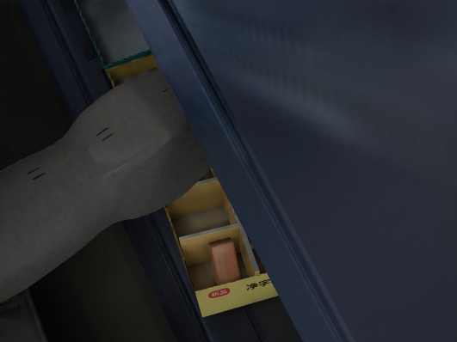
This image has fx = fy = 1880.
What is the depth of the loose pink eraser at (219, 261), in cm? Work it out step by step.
Physical size: about 2.6 cm
Edges: (211, 263), (236, 258)
Size in the image = sqrt((236 - 211)^2 + (263 - 258)^2) = 25 px
Depth = focal length * physical size / size in the image = 1880 * 2.6 / 25 = 195.5 cm
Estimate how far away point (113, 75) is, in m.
2.06
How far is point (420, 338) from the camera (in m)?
1.60
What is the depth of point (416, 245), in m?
1.64
